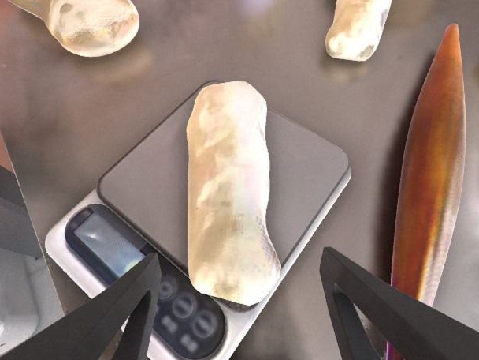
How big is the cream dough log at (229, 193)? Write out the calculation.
True size: about 13.0 cm
Opposite edges: (223, 83), (236, 302)
Size in the image = sqrt((236 - 223)^2 + (302 - 83)^2) = 219 px
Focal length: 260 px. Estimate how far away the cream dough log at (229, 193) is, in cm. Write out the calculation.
Depth = focal length * true size / size in the image = 260 * 13.0 / 219 = 15.4 cm
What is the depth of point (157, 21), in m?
0.284
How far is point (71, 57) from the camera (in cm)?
26.2
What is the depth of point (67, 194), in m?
0.200
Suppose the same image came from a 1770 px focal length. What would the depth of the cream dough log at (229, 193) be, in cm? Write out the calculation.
Depth = focal length * true size / size in the image = 1770 * 13.0 / 219 = 105.1 cm
